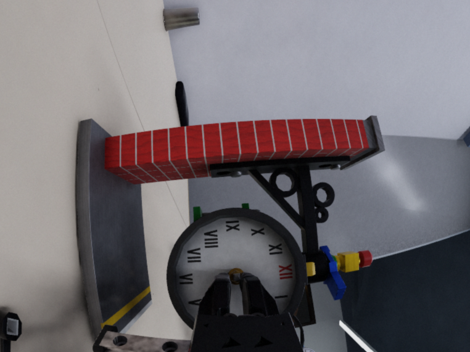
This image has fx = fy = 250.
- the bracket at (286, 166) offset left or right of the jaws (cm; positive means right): 4.2
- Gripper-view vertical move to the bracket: up
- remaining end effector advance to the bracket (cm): 4.7
